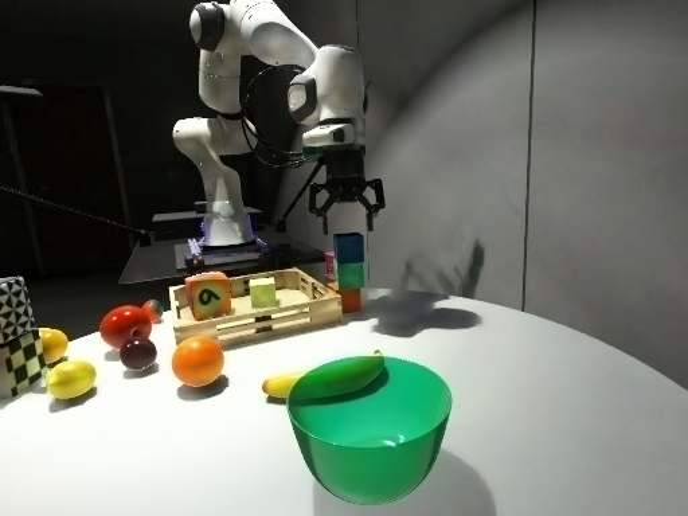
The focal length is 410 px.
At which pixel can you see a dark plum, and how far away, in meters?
[135,358], 0.609 meters

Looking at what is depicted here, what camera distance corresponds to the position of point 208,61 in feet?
3.580

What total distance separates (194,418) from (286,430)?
124 millimetres

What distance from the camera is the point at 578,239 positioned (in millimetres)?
1215

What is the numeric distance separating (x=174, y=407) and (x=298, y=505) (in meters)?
0.246

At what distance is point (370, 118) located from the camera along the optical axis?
2303mm

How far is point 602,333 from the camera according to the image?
3.887ft

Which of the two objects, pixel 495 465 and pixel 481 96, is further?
pixel 481 96

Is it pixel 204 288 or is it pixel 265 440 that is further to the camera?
pixel 204 288

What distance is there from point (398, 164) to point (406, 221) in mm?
294

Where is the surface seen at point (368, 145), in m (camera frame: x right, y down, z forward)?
(0.145, -0.654, 2.362)

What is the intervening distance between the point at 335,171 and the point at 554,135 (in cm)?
84.5

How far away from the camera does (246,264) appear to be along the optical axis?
1.210m

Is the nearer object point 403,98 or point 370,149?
point 403,98

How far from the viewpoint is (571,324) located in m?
1.276

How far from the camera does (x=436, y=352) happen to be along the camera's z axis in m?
0.639

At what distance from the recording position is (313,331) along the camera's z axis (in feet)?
2.466

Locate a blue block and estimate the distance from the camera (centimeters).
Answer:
(348, 250), 80.3 centimeters

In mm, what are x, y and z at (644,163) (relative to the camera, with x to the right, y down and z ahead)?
(756, -238, 1020)

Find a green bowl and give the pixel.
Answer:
[382, 437]

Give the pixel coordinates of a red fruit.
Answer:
[118, 333]

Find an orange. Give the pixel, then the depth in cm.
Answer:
(191,363), 54.4 cm
